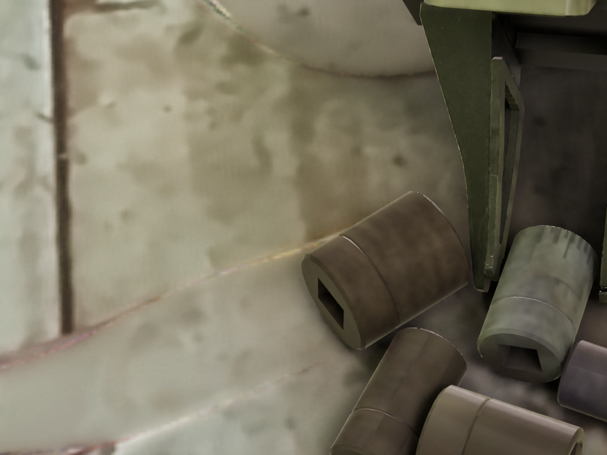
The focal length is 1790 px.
Prompt: So how far away from us is the grey socket located at x=531, y=292 in this picture?
Response: roughly 492mm

Prompt: Give me the range from the camera to the surface at x=465, y=144.
Response: roughly 502mm

Prompt: The surface at x=562, y=301 closer than 1000mm to the lens?
Response: yes

Prompt: Is the separation between the surface at x=604, y=8 and the camera under 240mm?
Response: no

Prompt: How far away from the viewer does the surface at x=411, y=404 sit?
Response: roughly 480mm

Prompt: Where along the depth axis is the surface at x=475, y=215, counting from the camera?
Response: roughly 506mm

Prompt: Depth reading at the surface at x=528, y=365?
Response: roughly 499mm

